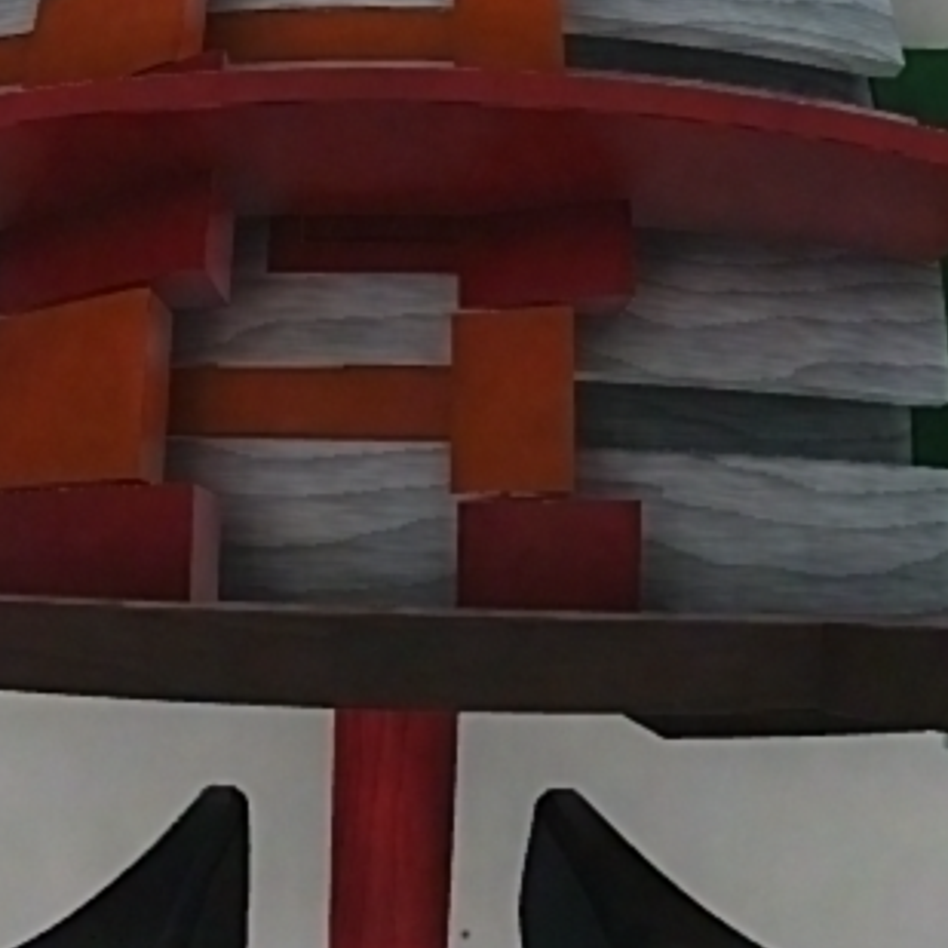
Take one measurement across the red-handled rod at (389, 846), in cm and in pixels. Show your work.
Physical span: about 1.6 cm
Edges: (331, 844), (453, 849)
Span in pixels = sqrt((453 - 331)^2 + (849 - 844)^2) = 122 px
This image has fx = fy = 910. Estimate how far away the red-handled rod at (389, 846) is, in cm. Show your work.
Distance = focal length * physical span / span in pixels = 910 * 1.6 / 122 = 11.9 cm
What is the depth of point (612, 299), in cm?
9.1
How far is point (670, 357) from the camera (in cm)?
9.7
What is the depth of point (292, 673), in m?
0.066
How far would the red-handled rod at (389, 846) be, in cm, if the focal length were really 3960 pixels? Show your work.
Distance = focal length * physical span / span in pixels = 3960 * 1.6 / 122 = 51.9 cm
